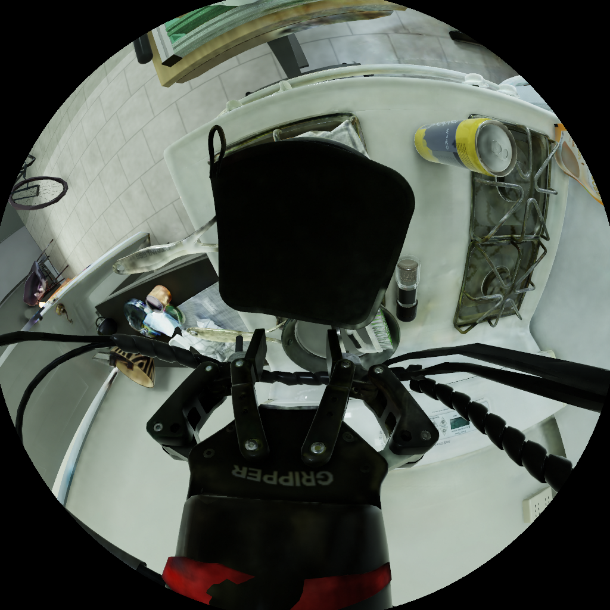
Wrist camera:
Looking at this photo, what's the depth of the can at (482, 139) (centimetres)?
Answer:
9.8
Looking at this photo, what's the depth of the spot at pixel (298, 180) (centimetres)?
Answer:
15.7
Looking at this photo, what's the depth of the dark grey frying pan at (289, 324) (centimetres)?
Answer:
36.5
